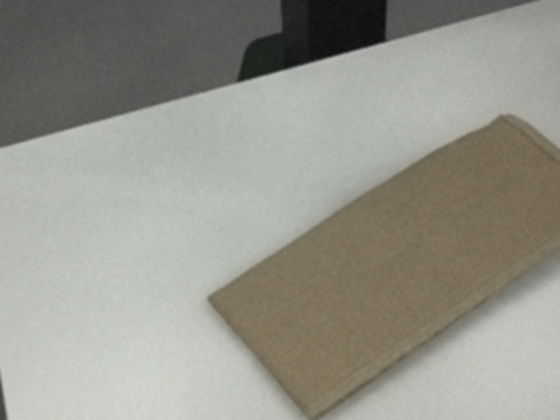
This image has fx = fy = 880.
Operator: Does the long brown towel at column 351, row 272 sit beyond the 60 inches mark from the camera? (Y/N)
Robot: N
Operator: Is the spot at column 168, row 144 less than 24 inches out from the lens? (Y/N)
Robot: N
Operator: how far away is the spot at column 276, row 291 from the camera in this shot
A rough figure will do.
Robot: 32 inches
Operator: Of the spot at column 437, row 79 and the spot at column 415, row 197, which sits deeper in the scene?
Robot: The spot at column 437, row 79
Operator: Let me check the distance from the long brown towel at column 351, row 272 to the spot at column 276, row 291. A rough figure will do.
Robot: 3 inches
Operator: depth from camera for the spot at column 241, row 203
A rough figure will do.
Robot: 36 inches
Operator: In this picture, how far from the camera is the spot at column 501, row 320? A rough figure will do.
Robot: 32 inches
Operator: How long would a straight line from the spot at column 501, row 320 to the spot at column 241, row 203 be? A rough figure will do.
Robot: 11 inches
